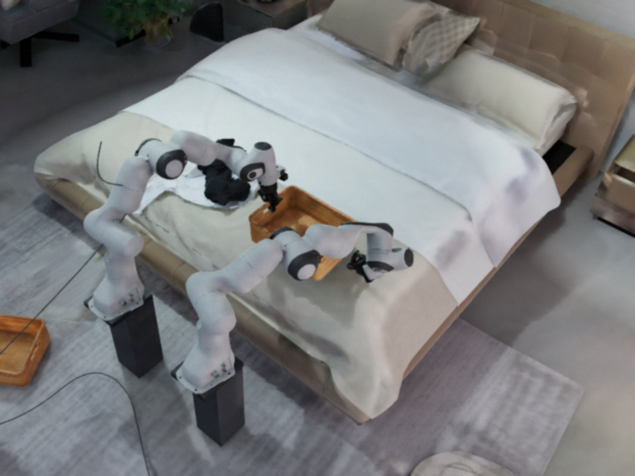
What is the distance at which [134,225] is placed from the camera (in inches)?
130.29

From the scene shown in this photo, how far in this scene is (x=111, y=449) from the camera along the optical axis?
9.007 ft

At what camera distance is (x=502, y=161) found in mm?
3374

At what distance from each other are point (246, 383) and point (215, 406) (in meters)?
0.433

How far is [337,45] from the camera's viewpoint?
421.5cm

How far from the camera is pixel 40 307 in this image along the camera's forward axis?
3238 millimetres

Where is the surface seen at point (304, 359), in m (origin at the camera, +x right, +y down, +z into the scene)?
(-0.053, 0.501, 2.814)

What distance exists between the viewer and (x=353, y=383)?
8.914 ft

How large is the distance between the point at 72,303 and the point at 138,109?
1.084 metres

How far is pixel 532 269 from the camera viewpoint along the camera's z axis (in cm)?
360.2

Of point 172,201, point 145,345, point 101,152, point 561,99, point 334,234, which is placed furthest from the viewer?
point 561,99

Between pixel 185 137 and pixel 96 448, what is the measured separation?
1.312 m

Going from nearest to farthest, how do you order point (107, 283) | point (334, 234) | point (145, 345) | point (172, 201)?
point (334, 234) < point (107, 283) < point (145, 345) < point (172, 201)

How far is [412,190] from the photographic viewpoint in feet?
10.681

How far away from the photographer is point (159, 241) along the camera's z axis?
3.245 m

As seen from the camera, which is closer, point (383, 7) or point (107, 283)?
point (107, 283)

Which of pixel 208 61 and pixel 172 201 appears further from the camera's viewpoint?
pixel 208 61

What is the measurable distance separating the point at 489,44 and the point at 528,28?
0.271 m

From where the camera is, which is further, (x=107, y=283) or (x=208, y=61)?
(x=208, y=61)

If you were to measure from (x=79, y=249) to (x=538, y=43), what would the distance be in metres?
2.761

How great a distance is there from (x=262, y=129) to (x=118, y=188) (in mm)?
1248

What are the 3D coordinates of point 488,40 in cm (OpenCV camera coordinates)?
(101.6, -117.4, 404.7)

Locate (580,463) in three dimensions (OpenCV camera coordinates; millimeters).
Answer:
(1094, 936, 2823)
